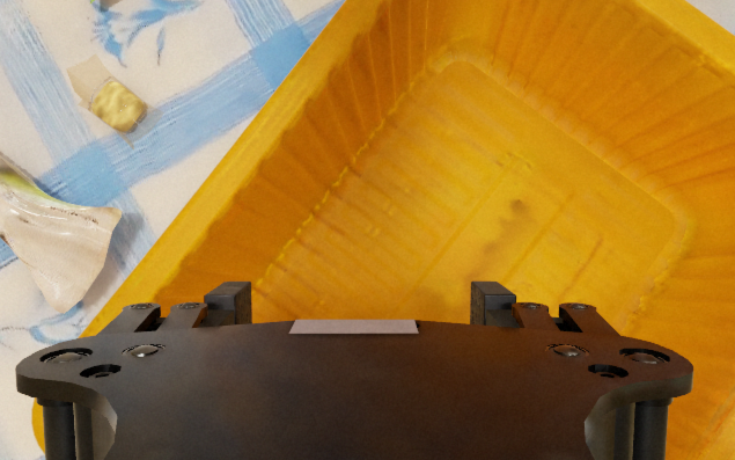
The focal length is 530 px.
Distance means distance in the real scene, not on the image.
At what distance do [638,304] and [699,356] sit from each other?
0.145 ft

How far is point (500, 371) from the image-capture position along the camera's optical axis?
0.221ft

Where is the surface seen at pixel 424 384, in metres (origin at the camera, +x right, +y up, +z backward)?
(0.007, -0.018, -0.063)

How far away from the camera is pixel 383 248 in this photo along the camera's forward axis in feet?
0.85

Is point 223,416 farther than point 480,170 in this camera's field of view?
No

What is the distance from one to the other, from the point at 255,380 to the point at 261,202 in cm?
15.7

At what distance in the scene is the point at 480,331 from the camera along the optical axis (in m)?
0.09

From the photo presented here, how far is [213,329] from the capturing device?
0.09 metres

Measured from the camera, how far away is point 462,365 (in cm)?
7.0

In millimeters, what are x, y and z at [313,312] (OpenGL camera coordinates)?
(-26, -40, -256)

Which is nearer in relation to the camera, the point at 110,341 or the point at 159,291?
the point at 110,341

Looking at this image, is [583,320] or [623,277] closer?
[583,320]

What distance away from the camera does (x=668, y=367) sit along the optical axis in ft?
0.23

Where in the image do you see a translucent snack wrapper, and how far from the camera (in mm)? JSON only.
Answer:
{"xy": [74, 247], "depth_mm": 235}

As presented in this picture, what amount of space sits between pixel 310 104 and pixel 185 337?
137 mm

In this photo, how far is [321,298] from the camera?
25.6cm

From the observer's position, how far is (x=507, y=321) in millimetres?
117

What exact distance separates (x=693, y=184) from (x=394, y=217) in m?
0.14
